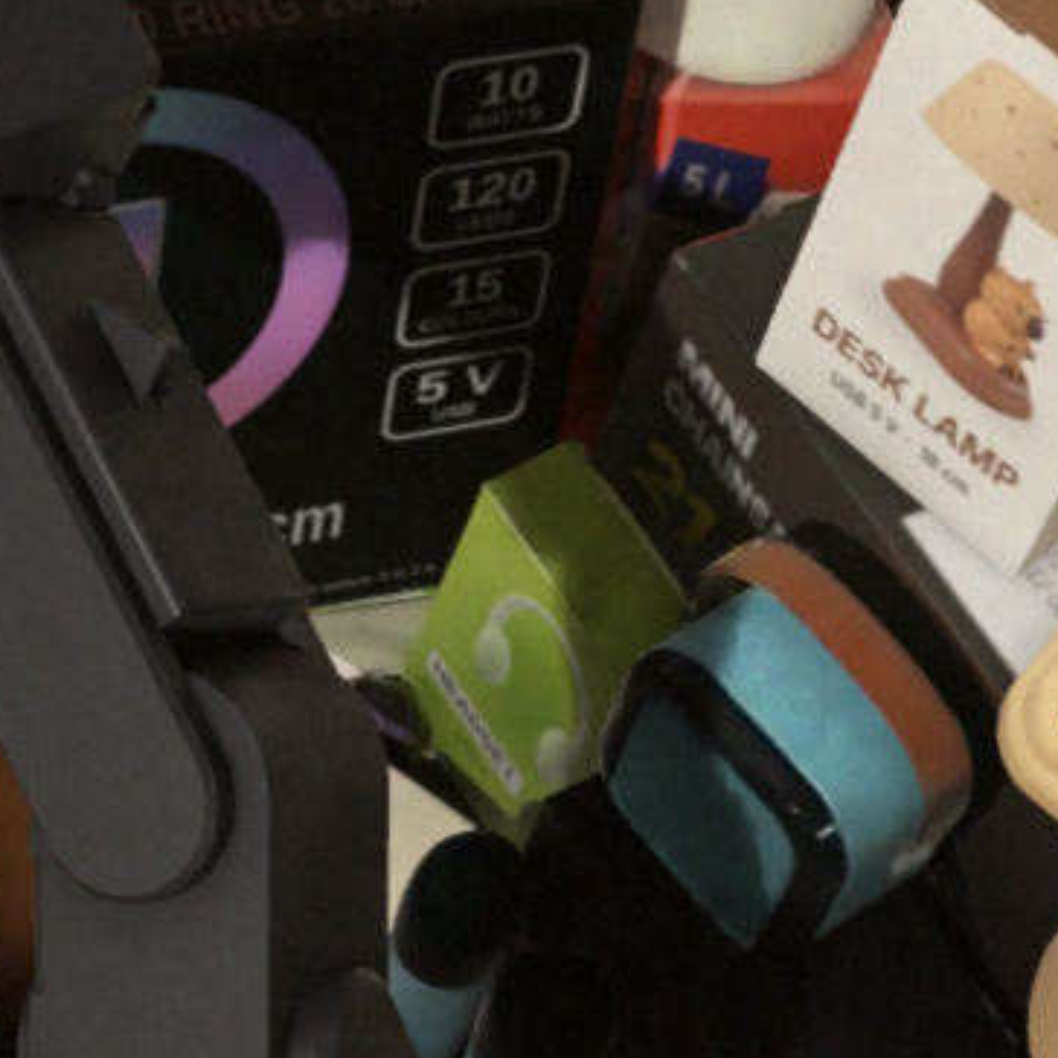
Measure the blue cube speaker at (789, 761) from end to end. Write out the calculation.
Actual size ≈ 9.4 cm
Endpoints: (677, 634), (897, 884)
Apparent size = √((897 - 677)² + (884 - 634)²) = 333 px
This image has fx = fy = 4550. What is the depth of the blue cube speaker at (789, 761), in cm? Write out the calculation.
Distance = focal length × actual size / apparent size = 4550 × 9.4 / 333 = 128.4 cm
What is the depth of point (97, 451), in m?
0.952
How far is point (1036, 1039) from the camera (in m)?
1.134
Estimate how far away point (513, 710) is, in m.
1.431
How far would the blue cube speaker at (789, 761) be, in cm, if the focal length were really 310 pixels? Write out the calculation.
Distance = focal length × actual size / apparent size = 310 × 9.4 / 333 = 8.8 cm
